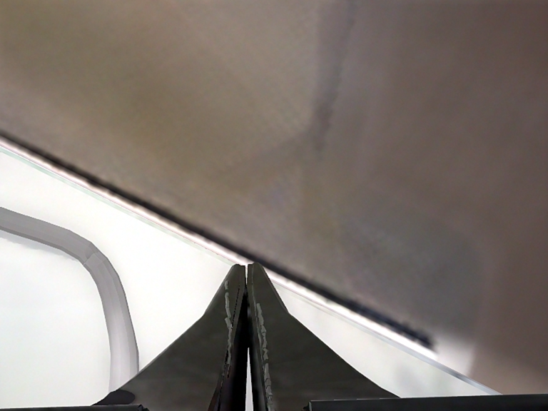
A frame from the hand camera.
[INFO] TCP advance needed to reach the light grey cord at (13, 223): 1cm
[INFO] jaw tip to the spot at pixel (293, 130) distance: 4cm
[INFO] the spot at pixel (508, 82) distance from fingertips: 9cm
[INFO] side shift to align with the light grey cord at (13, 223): 6cm left
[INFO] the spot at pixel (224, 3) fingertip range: 7cm
